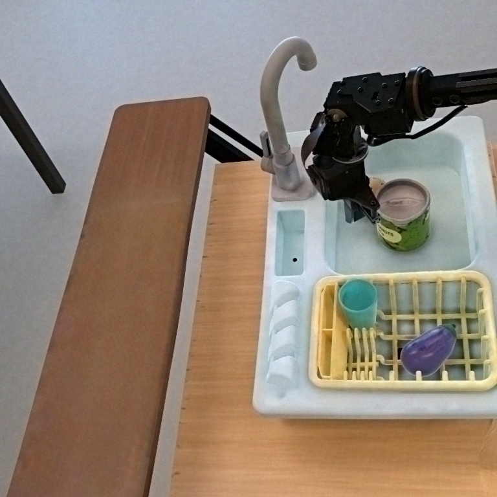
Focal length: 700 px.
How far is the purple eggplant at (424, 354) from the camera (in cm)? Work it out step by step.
Actual size ~ 6.6 cm
Endpoints: (404, 367), (456, 336)
Size in the image = sqrt((456 - 404)**2 + (367 - 336)**2) = 61 px
Depth = focal length * actual size / size in the image = 700 * 6.6 / 61 = 75.7 cm
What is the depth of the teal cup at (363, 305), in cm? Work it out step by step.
Actual size ~ 3.7 cm
Endpoints: (341, 305), (377, 305)
Size in the image = 377 - 341 = 36 px
Depth = focal length * actual size / size in the image = 700 * 3.7 / 36 = 71.9 cm
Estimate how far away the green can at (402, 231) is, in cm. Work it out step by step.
Actual size ~ 6.2 cm
Endpoints: (378, 237), (430, 225)
Size in the image = sqrt((430 - 378)**2 + (237 - 225)**2) = 53 px
Depth = focal length * actual size / size in the image = 700 * 6.2 / 53 = 81.9 cm
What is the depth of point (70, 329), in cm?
78.9
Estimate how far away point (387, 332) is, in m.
0.778
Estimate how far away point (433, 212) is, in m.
0.866
